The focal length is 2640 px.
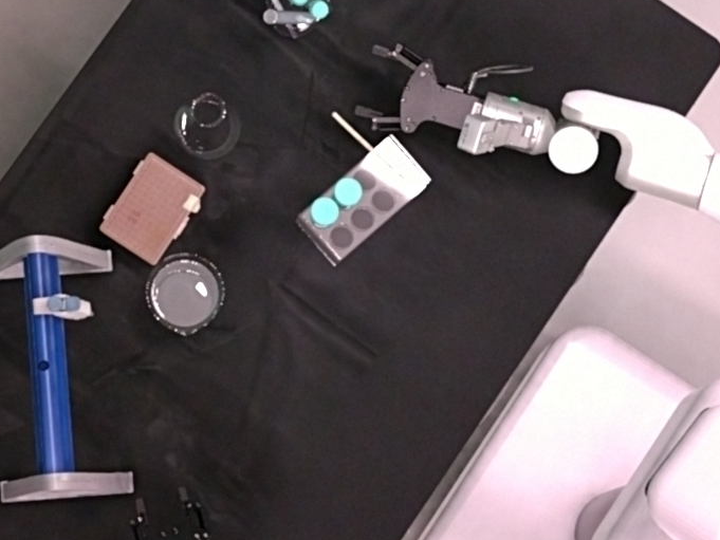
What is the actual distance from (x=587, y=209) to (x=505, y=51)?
22.4 centimetres

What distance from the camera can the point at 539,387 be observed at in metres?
3.80

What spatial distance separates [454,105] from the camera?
318.6cm

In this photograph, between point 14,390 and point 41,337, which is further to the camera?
point 14,390

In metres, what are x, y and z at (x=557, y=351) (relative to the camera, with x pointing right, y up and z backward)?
(0.284, -0.117, -3.812)

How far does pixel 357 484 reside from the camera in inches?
128.67

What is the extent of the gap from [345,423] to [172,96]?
46.0cm

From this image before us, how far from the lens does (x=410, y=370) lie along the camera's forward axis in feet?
10.78

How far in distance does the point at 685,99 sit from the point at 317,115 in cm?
46.4

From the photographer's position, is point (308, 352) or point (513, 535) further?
point (513, 535)

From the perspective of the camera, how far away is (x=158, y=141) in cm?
329.0

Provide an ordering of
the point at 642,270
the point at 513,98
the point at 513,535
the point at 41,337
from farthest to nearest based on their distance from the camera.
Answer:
the point at 642,270
the point at 513,535
the point at 513,98
the point at 41,337

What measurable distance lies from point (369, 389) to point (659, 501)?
69.6cm

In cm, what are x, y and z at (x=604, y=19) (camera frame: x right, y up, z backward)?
(30.8, 31.6, -334.4)

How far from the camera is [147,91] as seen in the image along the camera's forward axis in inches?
129.72

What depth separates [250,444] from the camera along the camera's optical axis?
3263 millimetres

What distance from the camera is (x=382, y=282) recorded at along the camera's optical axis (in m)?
3.29

